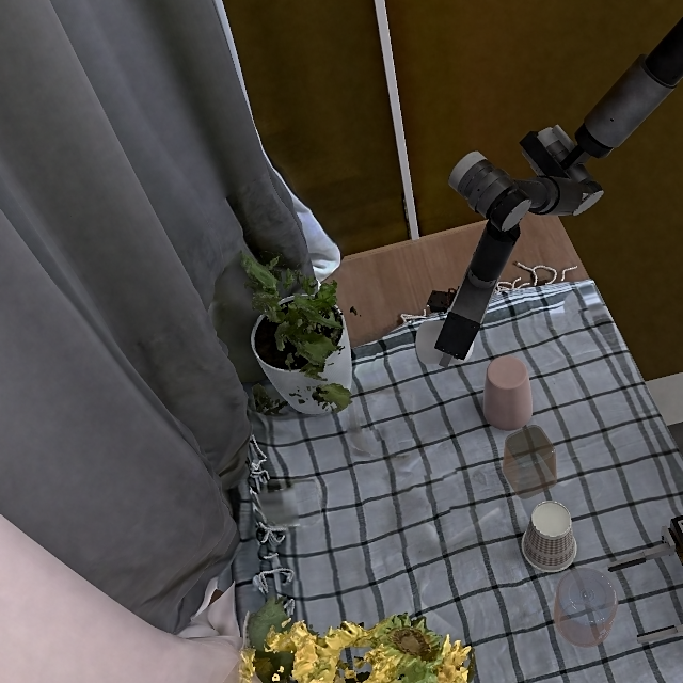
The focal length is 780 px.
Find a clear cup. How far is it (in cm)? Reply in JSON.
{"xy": [594, 597], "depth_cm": 91.5}
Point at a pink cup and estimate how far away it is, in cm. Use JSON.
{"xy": [510, 384], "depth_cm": 112.0}
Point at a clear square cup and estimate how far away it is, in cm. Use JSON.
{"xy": [527, 450], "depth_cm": 107.1}
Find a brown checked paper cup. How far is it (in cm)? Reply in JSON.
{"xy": [554, 521], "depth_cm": 100.8}
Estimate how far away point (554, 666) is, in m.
0.988
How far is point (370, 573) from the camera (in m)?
1.102
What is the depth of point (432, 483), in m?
1.169
